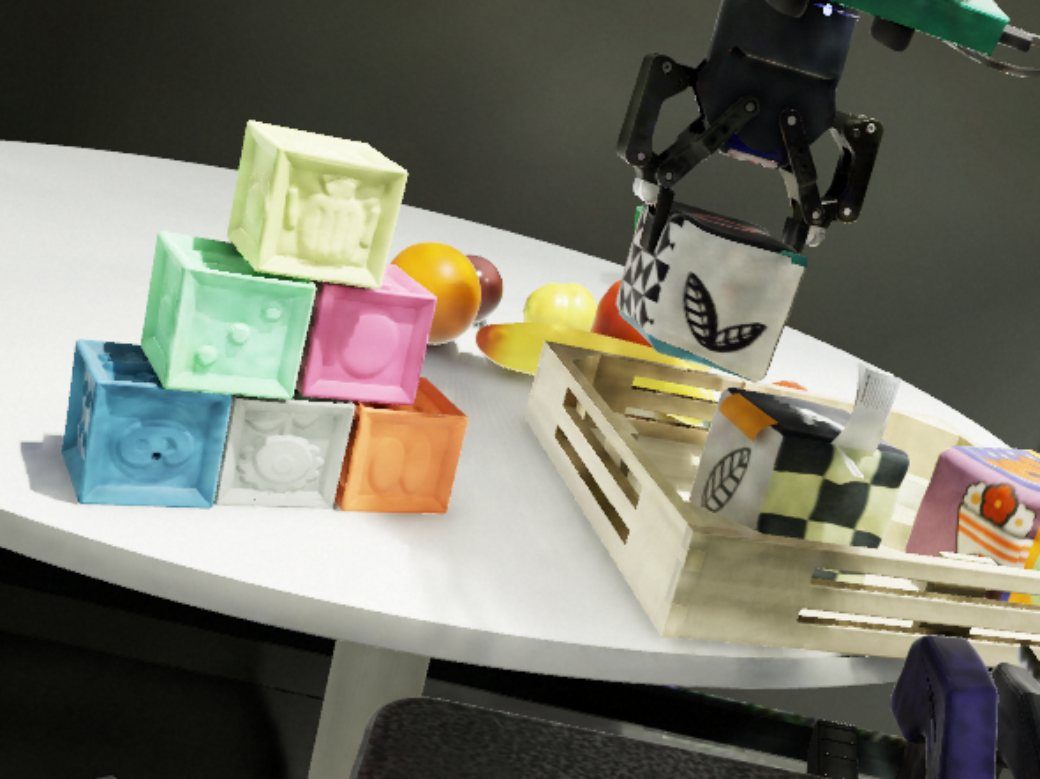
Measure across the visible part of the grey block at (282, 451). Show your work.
Real size ≈ 5.3 cm
Opposite edges: (224, 441), (341, 462)
Size in pixels = √((341 - 224)² + (462 - 441)²) = 119 px
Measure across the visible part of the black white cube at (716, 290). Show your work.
Real size ≈ 10.1 cm
Opposite edges: (626, 263), (789, 313)
Size in pixels = √((789 - 626)² + (313 - 263)²) = 170 px
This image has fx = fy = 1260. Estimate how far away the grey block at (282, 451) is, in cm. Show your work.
Depth = focal length × real size / size in pixels = 1260 × 5.3 / 119 = 56.1 cm
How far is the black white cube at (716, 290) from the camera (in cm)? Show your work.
Depth = focal length × real size / size in pixels = 1260 × 10.1 / 170 = 74.9 cm
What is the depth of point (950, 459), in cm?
68.3
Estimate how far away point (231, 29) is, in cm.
148.1
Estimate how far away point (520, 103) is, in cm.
153.1
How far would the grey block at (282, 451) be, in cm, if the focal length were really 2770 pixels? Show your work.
Depth = focal length × real size / size in pixels = 2770 × 5.3 / 119 = 123.4 cm
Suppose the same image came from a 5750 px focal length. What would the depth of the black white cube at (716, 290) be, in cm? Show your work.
Depth = focal length × real size / size in pixels = 5750 × 10.1 / 170 = 341.6 cm
